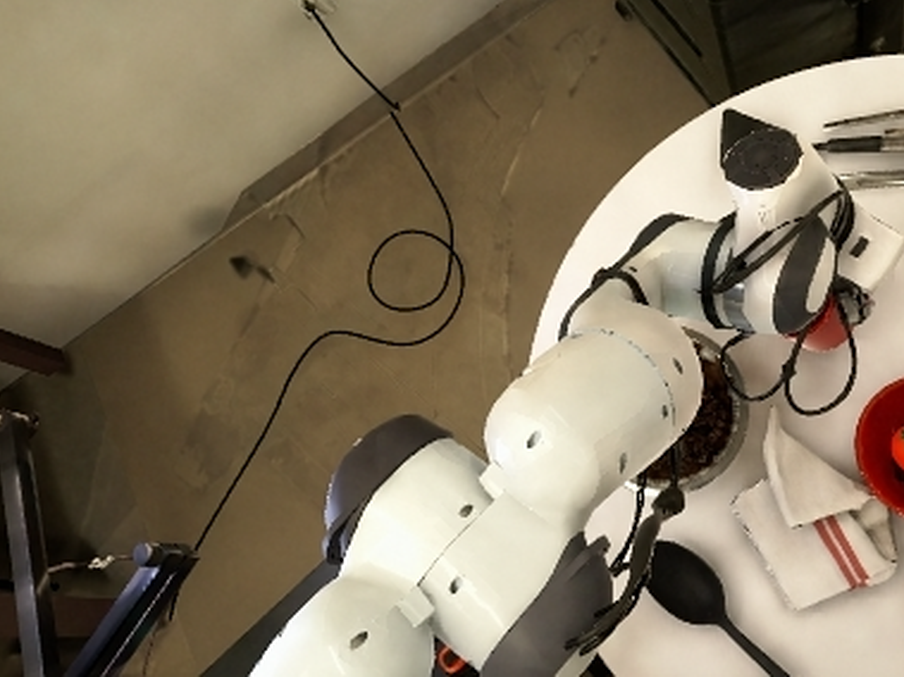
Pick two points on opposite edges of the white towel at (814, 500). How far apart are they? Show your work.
Actual size ≈ 13.1 cm
Opposite edges: (749, 538), (851, 480)
Apparent size = sqrt((851 - 749)^2 + (538 - 480)^2) = 117 px
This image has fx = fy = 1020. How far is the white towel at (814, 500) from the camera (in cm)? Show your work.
Depth = focal length * actual size / apparent size = 1020 * 13.1 / 117 = 114.2 cm
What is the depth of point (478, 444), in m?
2.099
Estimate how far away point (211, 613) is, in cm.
217.5
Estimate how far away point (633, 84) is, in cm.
225.2
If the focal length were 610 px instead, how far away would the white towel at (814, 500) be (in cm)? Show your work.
Depth = focal length * actual size / apparent size = 610 * 13.1 / 117 = 68.3 cm
